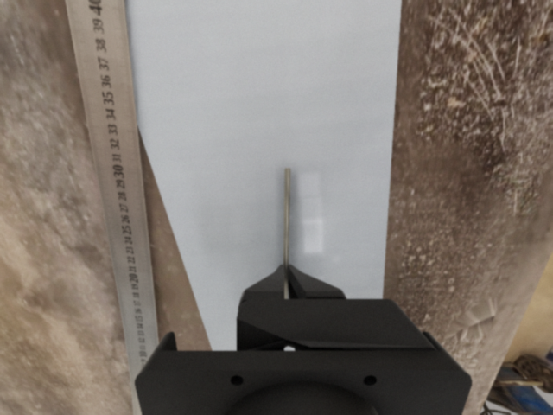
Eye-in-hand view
Tell me how far into the scene the steel ruler at x=110, y=86 sits, measured from the camera. Measure in mm. 122
Tell me how far into the scene the thin grey metal rod at x=286, y=207 sits, measured from the camera. Measure in mm. 137
Tell me how far into the scene point x=123, y=237 sits, measured from the camera. Measure in mm. 156
